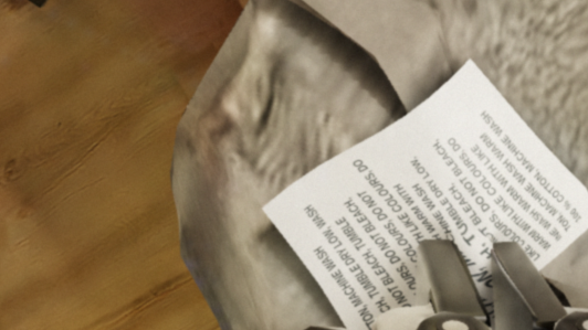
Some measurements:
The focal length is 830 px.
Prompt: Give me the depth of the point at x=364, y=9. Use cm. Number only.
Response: 17.3

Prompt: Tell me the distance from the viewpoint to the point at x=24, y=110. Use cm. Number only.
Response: 103.1

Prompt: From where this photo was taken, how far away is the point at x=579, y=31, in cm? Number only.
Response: 19.1

